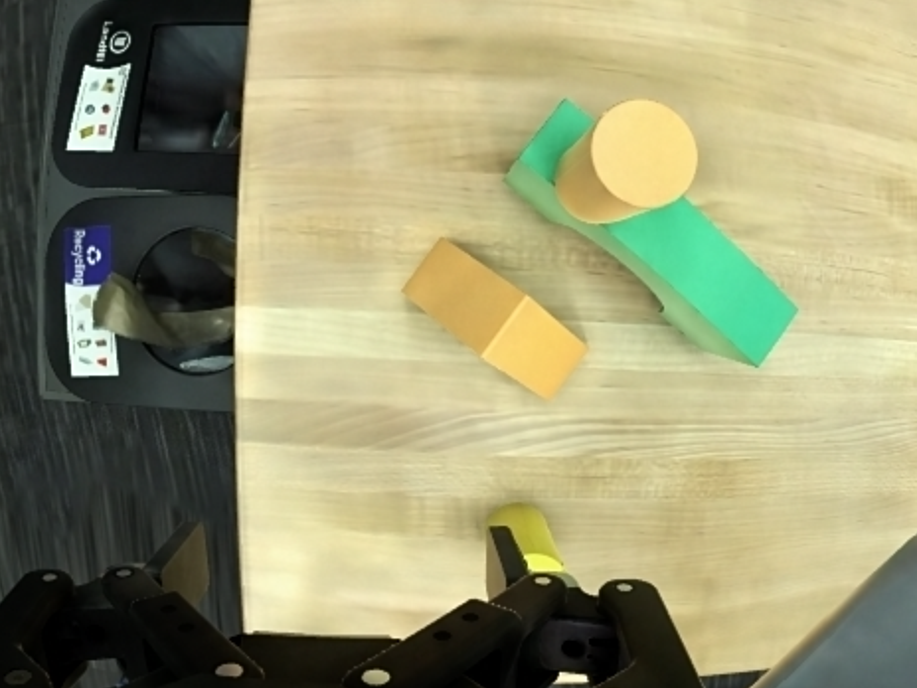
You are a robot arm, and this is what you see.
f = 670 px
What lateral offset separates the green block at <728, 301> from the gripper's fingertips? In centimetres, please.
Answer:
right 16.9 centimetres
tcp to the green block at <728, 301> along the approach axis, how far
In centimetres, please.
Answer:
roughly 8.9 centimetres
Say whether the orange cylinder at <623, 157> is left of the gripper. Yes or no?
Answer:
no
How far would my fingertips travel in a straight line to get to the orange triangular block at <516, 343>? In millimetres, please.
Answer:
roughly 155 millimetres
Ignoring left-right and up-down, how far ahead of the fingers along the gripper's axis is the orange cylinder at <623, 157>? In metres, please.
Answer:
roughly 0.016 metres
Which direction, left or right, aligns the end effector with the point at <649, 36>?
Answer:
right
